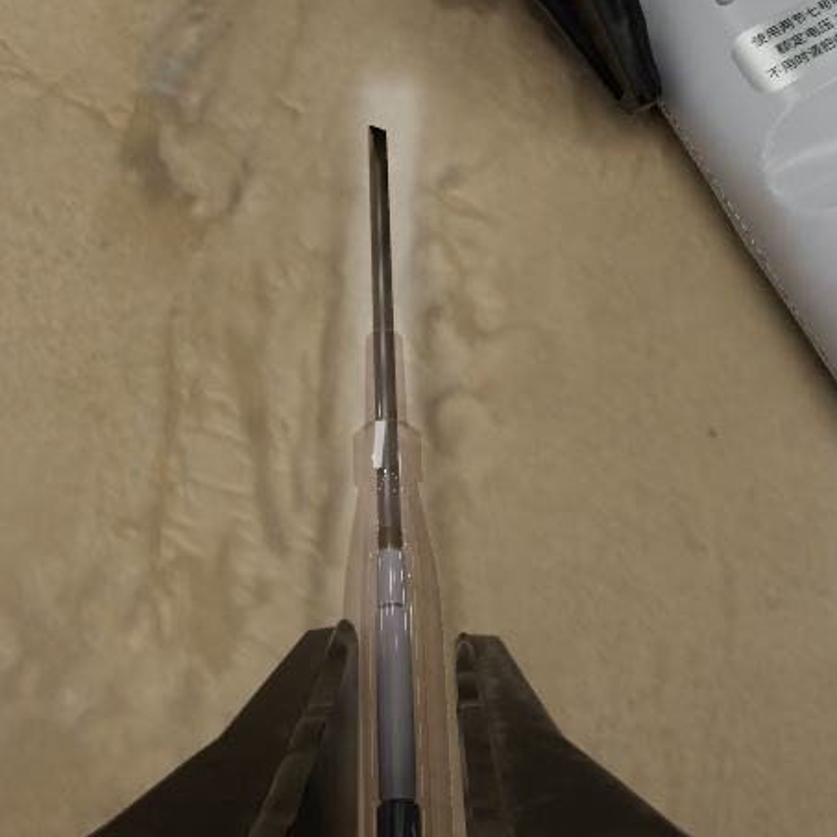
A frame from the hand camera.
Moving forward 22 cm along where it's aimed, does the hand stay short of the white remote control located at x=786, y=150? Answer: No
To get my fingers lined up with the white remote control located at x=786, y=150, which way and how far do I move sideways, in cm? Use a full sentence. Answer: The arm's lateral step to align the jaws with the white remote control located at x=786, y=150 is 6.7 cm to the right.
